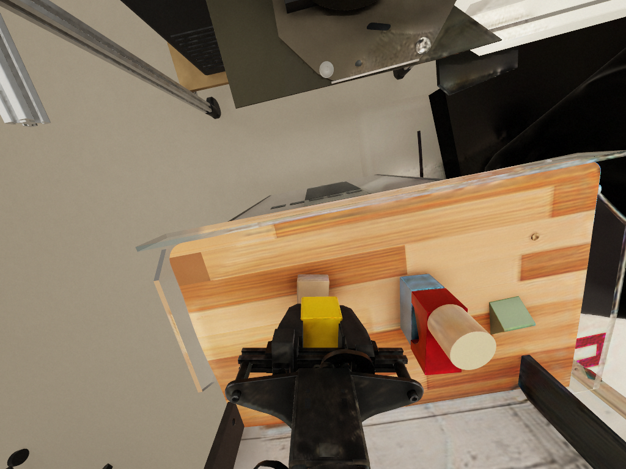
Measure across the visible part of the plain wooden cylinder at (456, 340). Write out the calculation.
True size ≈ 2.9 cm
Edge pixels: (445, 352), (476, 321)
Apparent size = √((476 − 445)² + (352 − 321)²) = 44 px
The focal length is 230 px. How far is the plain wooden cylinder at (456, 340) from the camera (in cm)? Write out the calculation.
Depth = focal length × true size ÷ apparent size = 230 × 2.9 ÷ 44 = 15.2 cm
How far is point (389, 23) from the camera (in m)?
0.149
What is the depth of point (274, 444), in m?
0.259
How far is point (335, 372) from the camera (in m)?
0.118
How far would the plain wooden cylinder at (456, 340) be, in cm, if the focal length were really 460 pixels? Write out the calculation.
Depth = focal length × true size ÷ apparent size = 460 × 2.9 ÷ 44 = 30.3 cm
